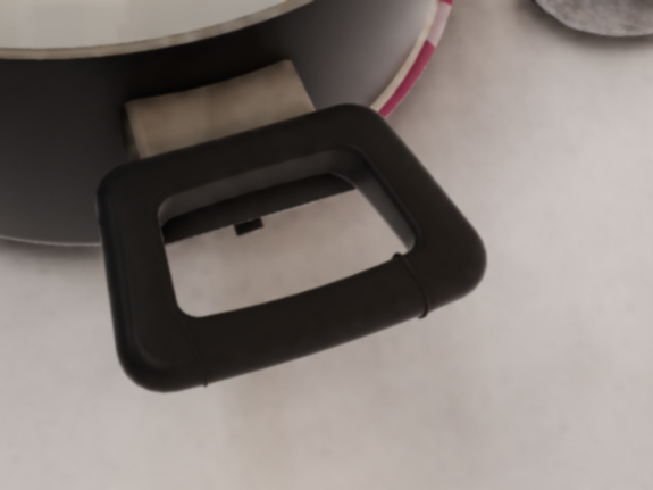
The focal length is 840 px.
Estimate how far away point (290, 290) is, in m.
0.270
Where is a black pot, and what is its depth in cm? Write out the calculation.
Position in the image: (141, 183)
Opposite edges: (135, 40), (135, 383)
Span in pixels = 383 − 40 = 343 px
Real span ≈ 7.1 cm
Depth = focal length × real span ÷ span in pixels = 840 × 7.1 ÷ 343 = 17.4 cm
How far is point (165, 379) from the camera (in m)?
0.155
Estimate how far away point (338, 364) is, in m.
0.262
